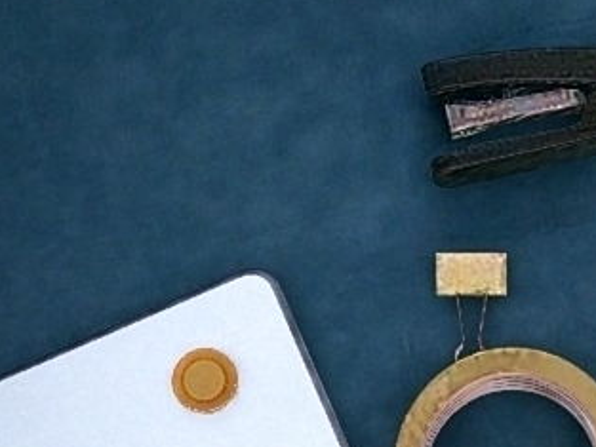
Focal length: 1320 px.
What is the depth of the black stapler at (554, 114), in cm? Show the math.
Real size ≈ 5.3 cm
Opposite edges: (543, 47), (562, 163)
Size in the image = √((562 - 543)² + (163 - 47)²) = 118 px
Depth = focal length · real size / size in the image = 1320 · 5.3 / 118 = 59.3 cm
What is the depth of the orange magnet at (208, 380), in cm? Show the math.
Real size ≈ 3.0 cm
Opposite edges: (171, 380), (237, 380)
Size in the image = 237 - 171 = 66 px
Depth = focal length · real size / size in the image = 1320 · 3.0 / 66 = 60.0 cm
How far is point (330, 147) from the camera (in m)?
0.625
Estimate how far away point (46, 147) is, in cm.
62.6
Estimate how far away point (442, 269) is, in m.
0.604
